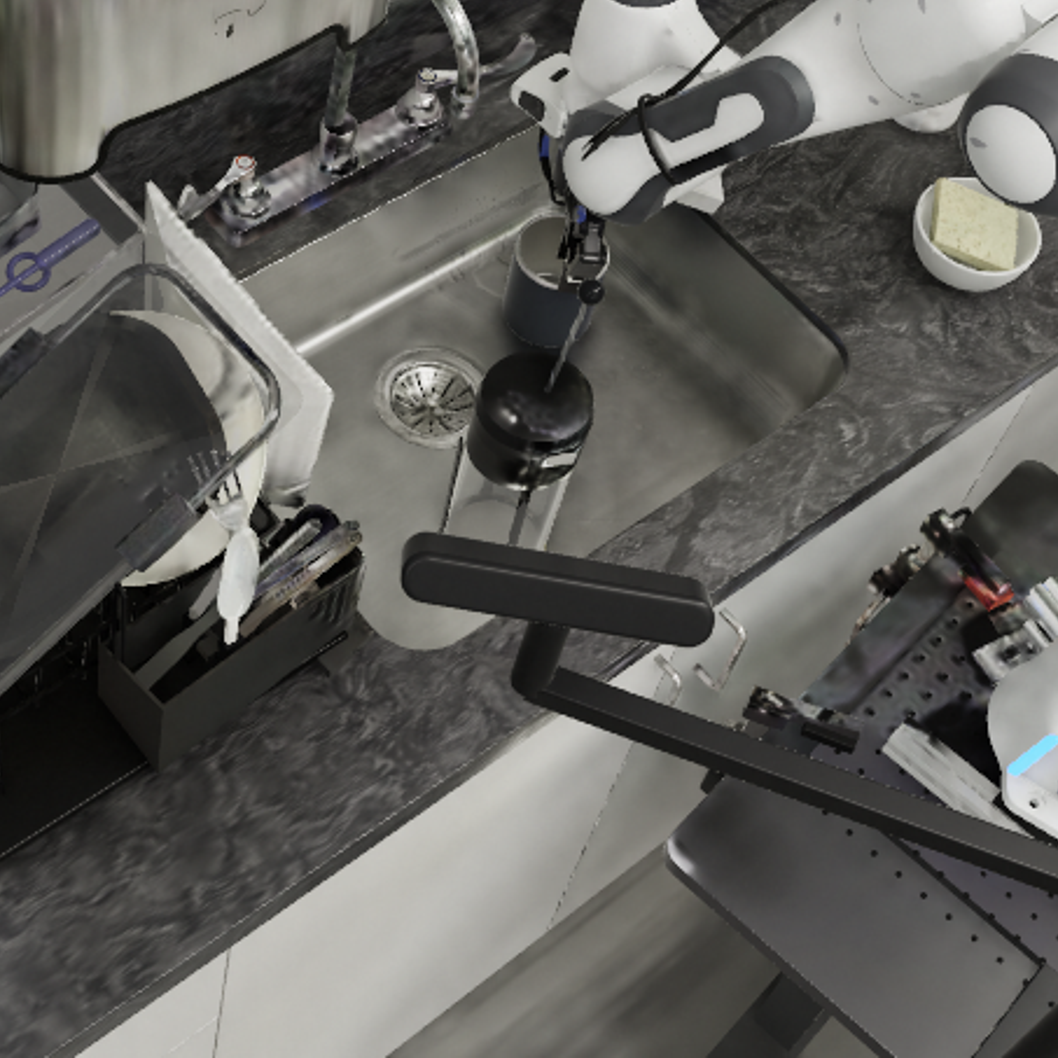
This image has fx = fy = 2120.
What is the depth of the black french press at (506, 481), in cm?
191.0
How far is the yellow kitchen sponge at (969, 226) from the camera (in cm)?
202.6
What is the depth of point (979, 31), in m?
1.38
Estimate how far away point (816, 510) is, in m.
1.79
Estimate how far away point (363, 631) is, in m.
1.65
